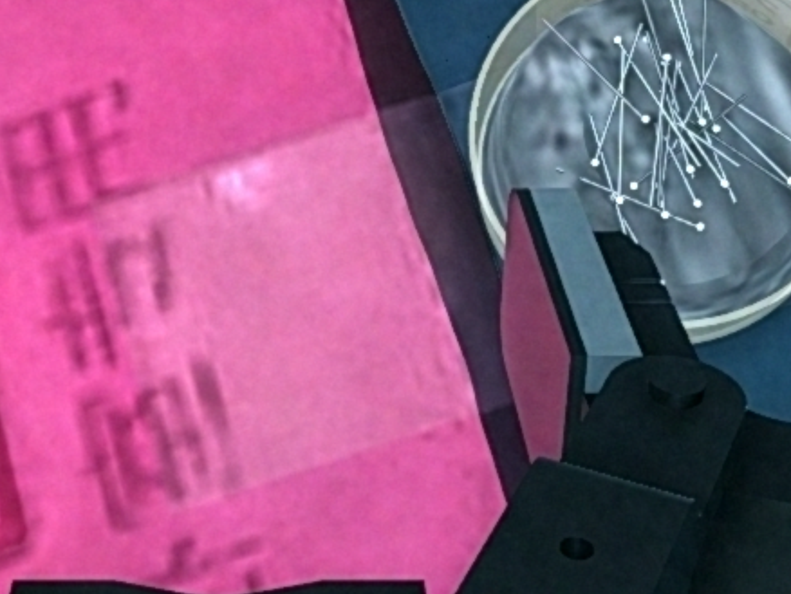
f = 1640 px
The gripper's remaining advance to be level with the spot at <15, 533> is 5 cm.
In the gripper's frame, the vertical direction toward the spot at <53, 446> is down.
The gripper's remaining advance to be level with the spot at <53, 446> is 6 cm.
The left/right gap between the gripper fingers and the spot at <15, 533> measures 4 cm left.
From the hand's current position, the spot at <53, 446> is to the left.
